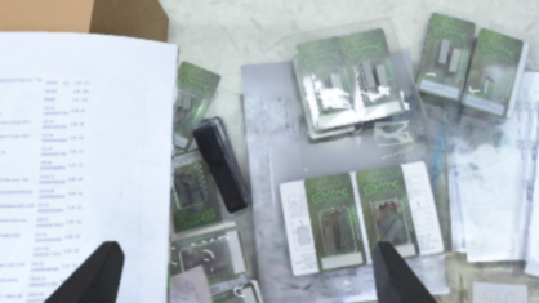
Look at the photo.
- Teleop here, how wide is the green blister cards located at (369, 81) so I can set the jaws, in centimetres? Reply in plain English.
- About 14.3 cm, judging by the image.
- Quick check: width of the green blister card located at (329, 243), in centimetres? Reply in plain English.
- 5.5 cm or so.
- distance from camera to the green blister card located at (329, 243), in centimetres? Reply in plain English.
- The green blister card located at (329, 243) sits about 36.0 cm away.
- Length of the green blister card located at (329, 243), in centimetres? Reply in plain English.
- 10.6 cm end to end.
